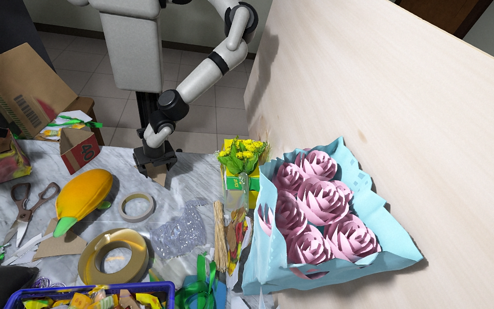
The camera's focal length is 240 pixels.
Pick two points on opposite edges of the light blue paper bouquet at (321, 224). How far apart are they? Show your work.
Actual span ≈ 19.9 cm
Opposite edges: (303, 148), (335, 283)
Apparent span = √((335 - 303)² + (283 - 148)²) = 139 px
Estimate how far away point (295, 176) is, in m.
0.36
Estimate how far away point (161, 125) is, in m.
0.60
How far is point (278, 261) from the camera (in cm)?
29.2
